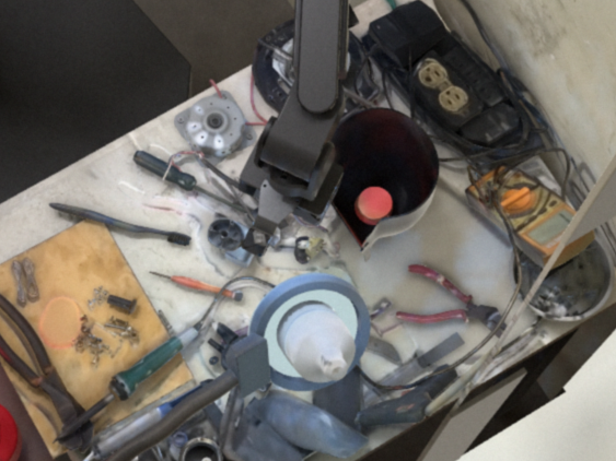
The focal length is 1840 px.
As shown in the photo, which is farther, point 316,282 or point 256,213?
point 256,213

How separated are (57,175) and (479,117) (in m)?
0.536

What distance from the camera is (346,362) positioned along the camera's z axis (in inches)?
77.01

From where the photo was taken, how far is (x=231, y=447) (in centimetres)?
217.0

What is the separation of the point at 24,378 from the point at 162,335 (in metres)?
0.174

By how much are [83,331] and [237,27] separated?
1011 millimetres

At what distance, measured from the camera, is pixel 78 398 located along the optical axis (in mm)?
2210

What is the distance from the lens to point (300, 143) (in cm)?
194.8

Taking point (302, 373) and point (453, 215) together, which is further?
point (453, 215)

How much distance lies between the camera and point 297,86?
1.944 meters

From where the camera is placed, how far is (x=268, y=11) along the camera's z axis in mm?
3123

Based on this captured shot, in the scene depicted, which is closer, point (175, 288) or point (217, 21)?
point (175, 288)

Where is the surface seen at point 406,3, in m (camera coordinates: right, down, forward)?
(0.128, -0.295, 2.395)

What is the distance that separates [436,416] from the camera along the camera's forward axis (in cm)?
293.5

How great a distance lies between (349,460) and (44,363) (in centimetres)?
38.6

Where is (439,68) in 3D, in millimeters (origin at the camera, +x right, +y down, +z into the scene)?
(165, -205, 2320)

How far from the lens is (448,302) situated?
2.280m
